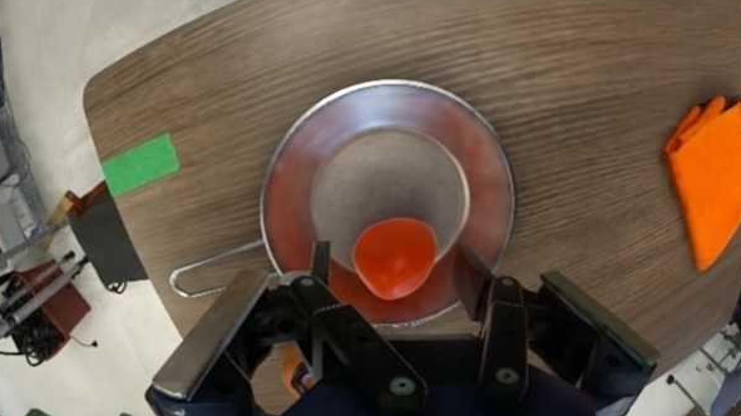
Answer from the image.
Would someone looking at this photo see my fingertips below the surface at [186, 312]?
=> No.
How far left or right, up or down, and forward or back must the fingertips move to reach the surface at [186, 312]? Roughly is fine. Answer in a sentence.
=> The fingertips will meet the surface at [186, 312] after a gripper-frame move of 14 cm left, 7 cm down and 3 cm forward.
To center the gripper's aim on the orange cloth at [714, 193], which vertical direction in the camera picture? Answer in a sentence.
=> As shown by the wrist cam, the gripper reaches the orange cloth at [714, 193] in aim by moving up.
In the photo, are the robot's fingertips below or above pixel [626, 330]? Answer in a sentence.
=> The robot's fingertips appear above pixel [626, 330] in the photo.
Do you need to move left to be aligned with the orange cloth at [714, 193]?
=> No.
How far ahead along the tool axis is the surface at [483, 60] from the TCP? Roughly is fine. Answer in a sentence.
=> Measured along the approach axis, the fingertips are short of the surface at [483, 60] by 3 cm.
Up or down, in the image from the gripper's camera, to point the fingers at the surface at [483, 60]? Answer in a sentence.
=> In the wrist camera image, pointing straight at the surface at [483, 60] requires the gripper to move up.
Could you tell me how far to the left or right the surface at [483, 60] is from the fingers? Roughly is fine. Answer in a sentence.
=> Measured left/right from the fingertips, the surface at [483, 60] sits 5 cm right.
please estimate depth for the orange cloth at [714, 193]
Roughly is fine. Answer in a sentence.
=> Seen from the camera, the orange cloth at [714, 193] lies at a depth of 17 cm.
